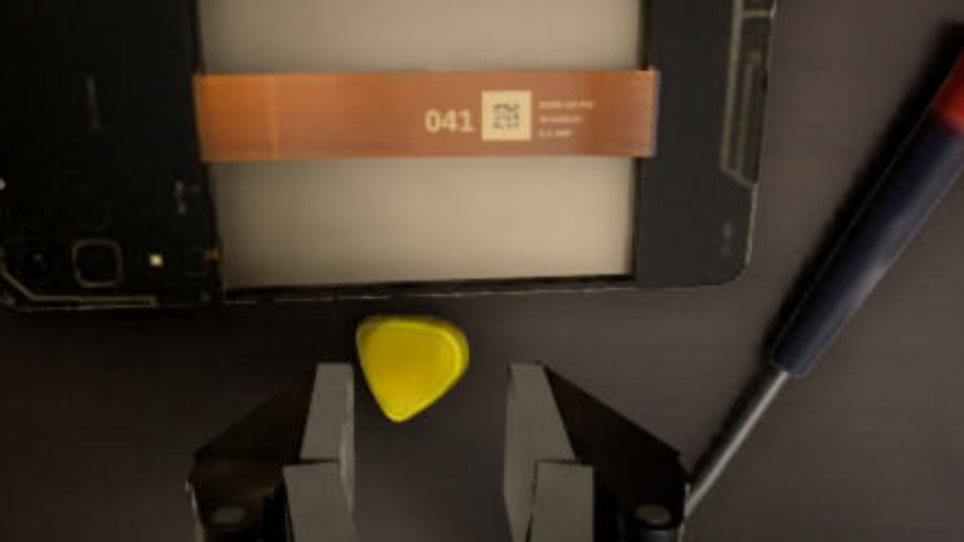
Prompt: offset fingertips→the red capped screwdriver at (825, 313), gripper frame, all three axes
Response: Right: 85 mm, up: 13 mm and forward: 29 mm.

Prompt: What is the current distance between the fingertips and the yellow pick at (401, 386)?
Response: 36 mm.

Prompt: Estimate the straight-line distance from the gripper tips to pixel (361, 432).
Response: 45 mm.

Prompt: Is the closest approach of the TCP's axis to pixel (858, 5) within 50 mm?
Response: No.

Prompt: Which gripper-frame move puts the fingers right at pixel (412, 441)?
Response: Left: 3 mm, down: 22 mm and forward: 38 mm.

Prompt: Measured only along the gripper's pointing direction, how far away from the fingertips is pixel (858, 5)?
Response: 39 mm.

